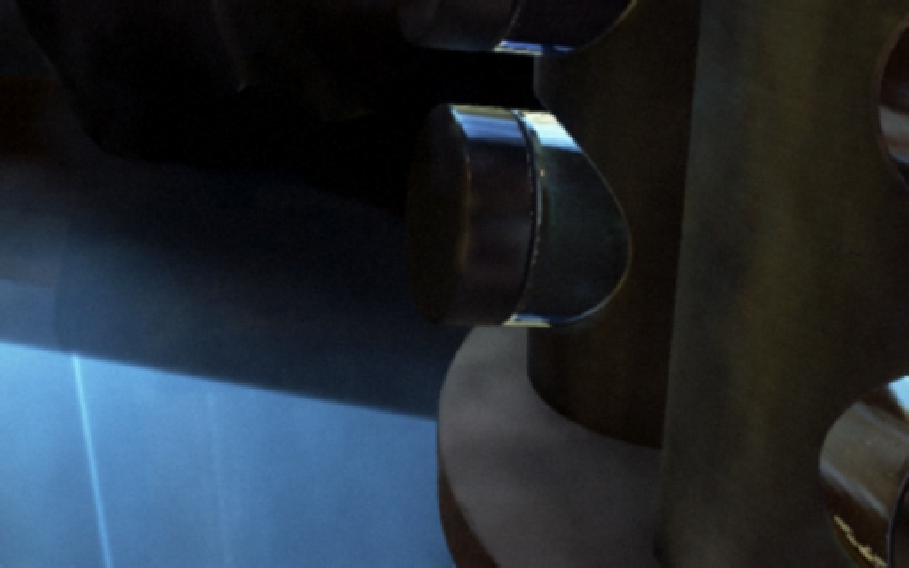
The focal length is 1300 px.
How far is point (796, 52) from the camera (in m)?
0.167
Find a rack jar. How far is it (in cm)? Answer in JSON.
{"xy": [506, 215], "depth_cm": 23.7}
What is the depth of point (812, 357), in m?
0.182
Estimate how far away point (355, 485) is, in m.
0.293
